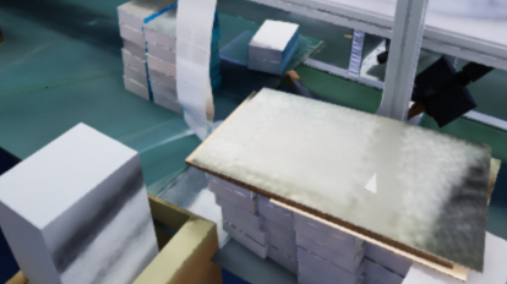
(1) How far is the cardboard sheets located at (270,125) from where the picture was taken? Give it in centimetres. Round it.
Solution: about 95cm
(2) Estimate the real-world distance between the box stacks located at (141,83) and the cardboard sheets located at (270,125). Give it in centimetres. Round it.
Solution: about 58cm
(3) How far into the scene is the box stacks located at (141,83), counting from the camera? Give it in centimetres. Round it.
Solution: about 140cm
